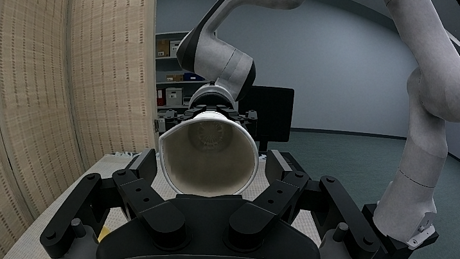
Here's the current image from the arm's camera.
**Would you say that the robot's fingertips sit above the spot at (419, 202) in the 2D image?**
Yes.

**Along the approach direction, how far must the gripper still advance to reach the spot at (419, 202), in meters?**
0.045 m more.

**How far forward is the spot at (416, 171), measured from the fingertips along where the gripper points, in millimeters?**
The spot at (416, 171): 73 mm.

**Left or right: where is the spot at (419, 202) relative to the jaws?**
I'm going with right.

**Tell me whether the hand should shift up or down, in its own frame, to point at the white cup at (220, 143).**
Move the gripper down.

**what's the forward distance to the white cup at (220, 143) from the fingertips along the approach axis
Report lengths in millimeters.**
Approximately 74 mm.

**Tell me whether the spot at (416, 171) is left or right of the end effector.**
The answer is right.

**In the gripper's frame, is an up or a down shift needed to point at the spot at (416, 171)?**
The gripper should go down.

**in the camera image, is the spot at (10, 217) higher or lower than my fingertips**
The spot at (10, 217) is lower in the camera image.

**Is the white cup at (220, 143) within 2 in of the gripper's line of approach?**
yes

